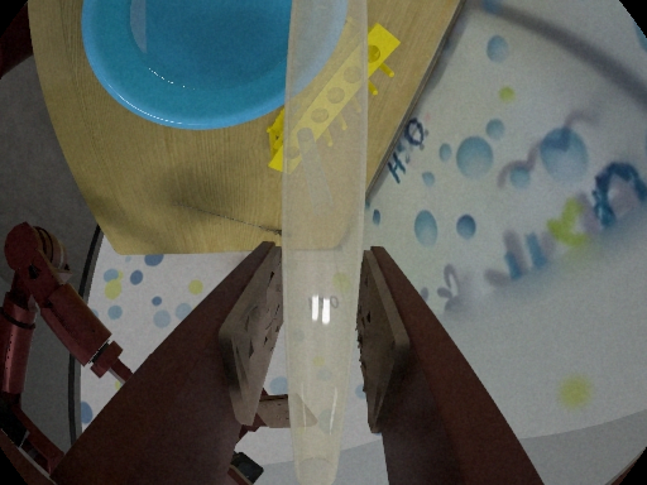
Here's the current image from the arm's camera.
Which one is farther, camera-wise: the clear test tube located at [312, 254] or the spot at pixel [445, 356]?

clear test tube located at [312, 254]

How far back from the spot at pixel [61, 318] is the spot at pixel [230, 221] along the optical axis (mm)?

342

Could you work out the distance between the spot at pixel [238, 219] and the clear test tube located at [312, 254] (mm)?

515

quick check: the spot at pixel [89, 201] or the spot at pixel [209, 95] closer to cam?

spot at pixel [209, 95]

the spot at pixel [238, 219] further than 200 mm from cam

yes

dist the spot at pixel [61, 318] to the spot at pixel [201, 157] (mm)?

323

